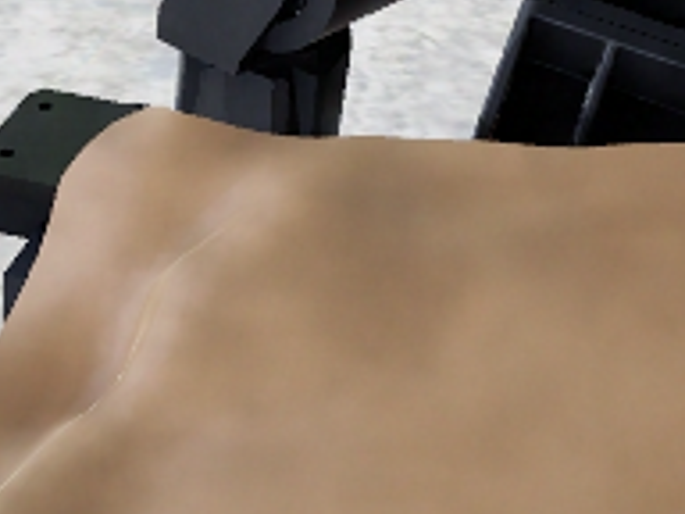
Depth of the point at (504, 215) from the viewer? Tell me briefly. Somewhere near 337 mm.
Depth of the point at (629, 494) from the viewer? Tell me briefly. Somewhere near 262 mm.
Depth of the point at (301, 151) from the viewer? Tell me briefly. Somewhere near 363 mm.
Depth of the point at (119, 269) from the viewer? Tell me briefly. Somewhere near 348 mm.
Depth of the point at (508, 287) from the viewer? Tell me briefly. Somewhere near 316 mm.
